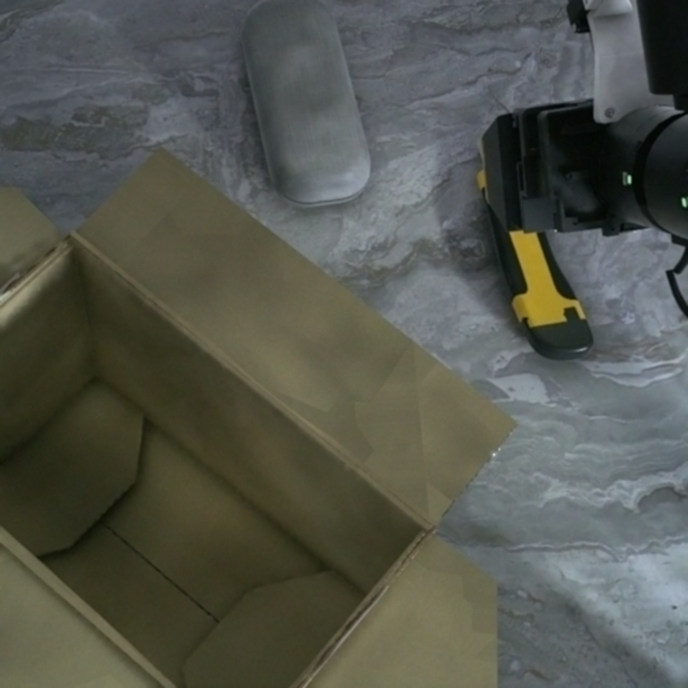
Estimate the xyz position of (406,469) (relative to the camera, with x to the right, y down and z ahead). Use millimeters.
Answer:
(28, 57, 581)

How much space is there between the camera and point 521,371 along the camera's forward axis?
791 mm

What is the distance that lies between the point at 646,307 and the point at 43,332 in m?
0.384

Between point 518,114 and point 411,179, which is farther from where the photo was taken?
point 411,179

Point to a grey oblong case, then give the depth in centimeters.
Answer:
[295, 51], 84.0 centimeters

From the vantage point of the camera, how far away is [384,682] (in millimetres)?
541

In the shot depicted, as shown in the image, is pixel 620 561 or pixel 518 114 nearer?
pixel 518 114

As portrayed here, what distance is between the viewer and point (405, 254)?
0.821 meters

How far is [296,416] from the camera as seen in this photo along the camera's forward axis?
23.19 inches

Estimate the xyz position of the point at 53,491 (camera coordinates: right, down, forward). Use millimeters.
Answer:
(-165, 83, 721)

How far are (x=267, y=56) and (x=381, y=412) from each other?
33.9 cm

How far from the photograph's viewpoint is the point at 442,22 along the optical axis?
908 mm

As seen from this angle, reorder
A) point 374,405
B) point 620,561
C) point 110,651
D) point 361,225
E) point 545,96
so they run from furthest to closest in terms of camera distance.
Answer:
point 545,96 > point 361,225 > point 620,561 > point 374,405 > point 110,651

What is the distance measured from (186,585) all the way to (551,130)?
318 mm

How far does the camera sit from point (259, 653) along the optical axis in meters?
0.693

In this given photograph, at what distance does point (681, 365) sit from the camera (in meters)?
0.802

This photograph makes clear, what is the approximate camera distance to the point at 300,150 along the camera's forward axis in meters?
0.806

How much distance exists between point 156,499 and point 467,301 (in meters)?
0.233
